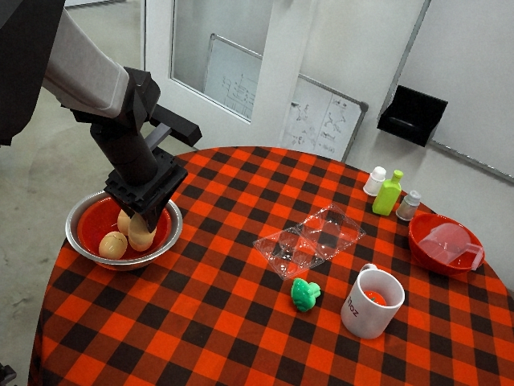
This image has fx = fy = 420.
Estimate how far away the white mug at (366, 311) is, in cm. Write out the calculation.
True size ≈ 12.3 cm
Endpoints: (354, 334), (389, 273)
Apparent size = sqrt((389 - 354)^2 + (334 - 273)^2) = 70 px
Distance from the camera = focal length * true size / apparent size = 420 * 12.3 / 70 = 73.8 cm
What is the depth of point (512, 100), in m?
1.488
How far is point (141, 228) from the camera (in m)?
0.676
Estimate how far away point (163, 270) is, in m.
0.772
